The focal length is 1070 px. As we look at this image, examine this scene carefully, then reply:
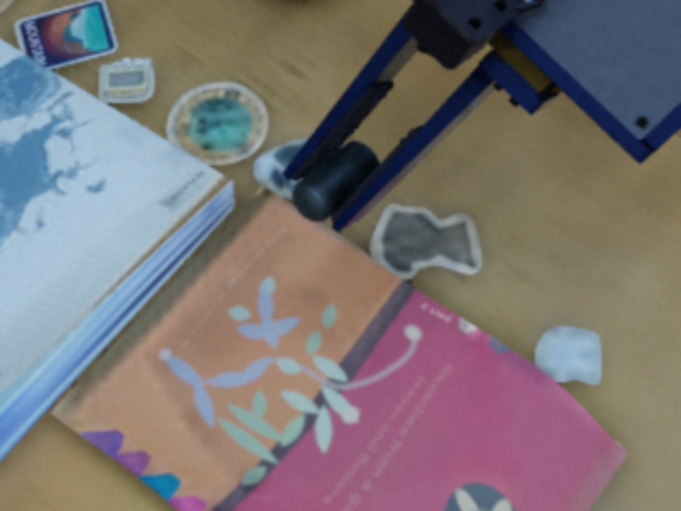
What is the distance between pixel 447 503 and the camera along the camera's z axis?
0.511 meters

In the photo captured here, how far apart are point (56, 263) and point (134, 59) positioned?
171mm

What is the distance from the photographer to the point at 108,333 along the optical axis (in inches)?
22.26

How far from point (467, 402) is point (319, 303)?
0.092 metres

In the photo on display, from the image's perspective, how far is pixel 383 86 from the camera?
416 mm

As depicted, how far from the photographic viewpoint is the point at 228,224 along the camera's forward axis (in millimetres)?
592

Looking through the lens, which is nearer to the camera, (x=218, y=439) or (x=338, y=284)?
(x=218, y=439)

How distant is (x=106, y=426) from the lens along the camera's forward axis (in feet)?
1.747

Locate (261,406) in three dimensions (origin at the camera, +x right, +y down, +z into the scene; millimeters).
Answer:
(-40, 76, 536)

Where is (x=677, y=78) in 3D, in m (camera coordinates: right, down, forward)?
(0.109, -0.057, 0.355)

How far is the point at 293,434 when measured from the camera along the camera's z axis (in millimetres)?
528

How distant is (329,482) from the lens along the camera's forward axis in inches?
20.33

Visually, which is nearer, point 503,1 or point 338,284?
point 503,1

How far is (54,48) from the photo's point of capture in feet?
2.218

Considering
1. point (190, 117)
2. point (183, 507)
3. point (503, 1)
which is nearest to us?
point (503, 1)

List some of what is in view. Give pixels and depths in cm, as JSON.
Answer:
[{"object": "green round sticker", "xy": [239, 132], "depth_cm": 64.1}, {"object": "grey sticker", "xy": [396, 247], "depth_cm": 60.0}, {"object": "white sticker", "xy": [585, 351], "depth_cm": 56.8}]

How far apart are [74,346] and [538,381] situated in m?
0.235

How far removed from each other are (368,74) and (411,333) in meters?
0.187
